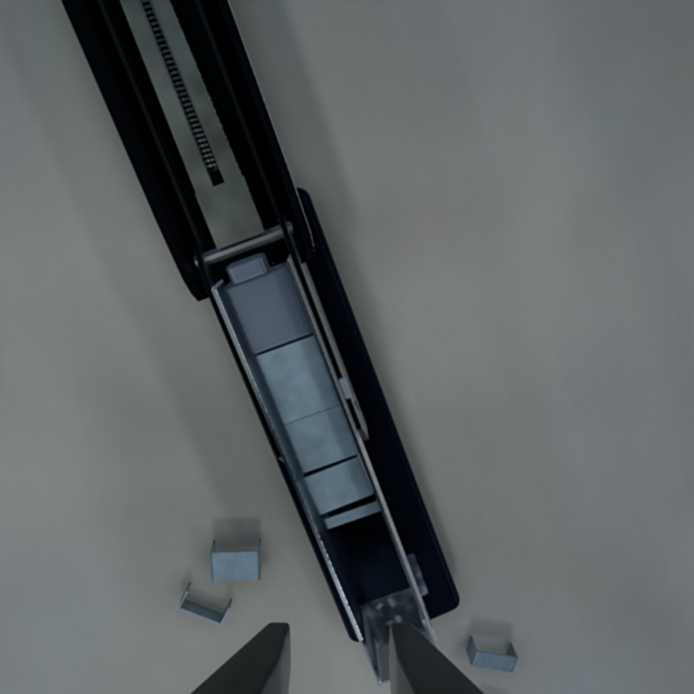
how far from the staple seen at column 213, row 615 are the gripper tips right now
~6.2 cm
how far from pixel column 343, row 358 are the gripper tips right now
~6.0 cm
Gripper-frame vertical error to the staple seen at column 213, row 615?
2.8 cm down
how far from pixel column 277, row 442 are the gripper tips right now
~4.0 cm
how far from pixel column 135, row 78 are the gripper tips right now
~11.3 cm
